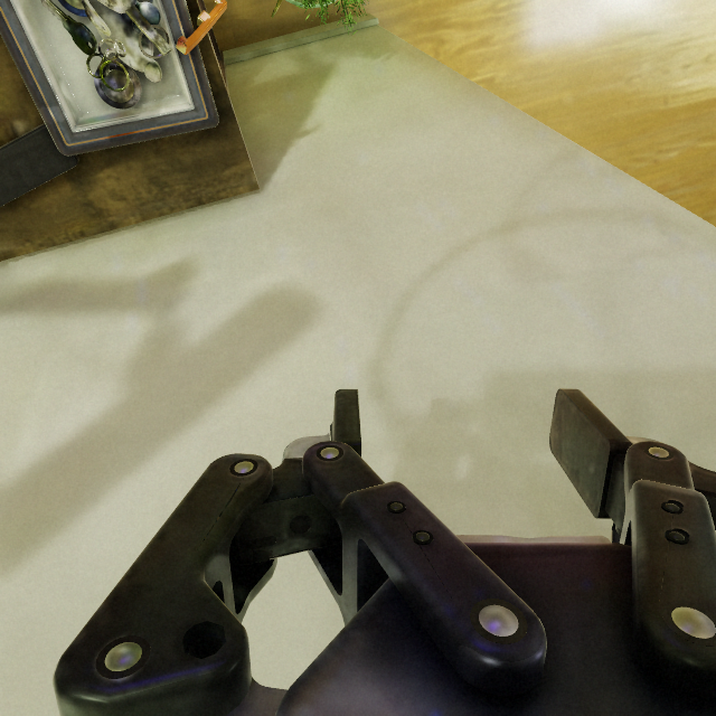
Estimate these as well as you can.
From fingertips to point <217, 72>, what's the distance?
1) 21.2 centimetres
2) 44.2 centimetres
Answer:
2)
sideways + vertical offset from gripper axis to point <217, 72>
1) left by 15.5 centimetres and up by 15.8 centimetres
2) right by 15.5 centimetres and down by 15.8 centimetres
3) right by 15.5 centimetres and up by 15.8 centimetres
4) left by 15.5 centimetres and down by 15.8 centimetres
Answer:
1)
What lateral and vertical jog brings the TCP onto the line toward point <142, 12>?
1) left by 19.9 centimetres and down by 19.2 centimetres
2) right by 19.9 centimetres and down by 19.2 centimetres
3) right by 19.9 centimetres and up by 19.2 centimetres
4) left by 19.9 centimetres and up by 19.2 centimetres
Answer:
4)
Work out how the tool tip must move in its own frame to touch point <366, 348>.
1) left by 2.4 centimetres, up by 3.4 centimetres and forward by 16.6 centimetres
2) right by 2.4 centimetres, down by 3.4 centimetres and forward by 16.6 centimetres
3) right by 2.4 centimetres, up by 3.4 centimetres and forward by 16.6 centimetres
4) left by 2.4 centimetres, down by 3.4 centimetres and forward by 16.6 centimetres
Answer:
4)
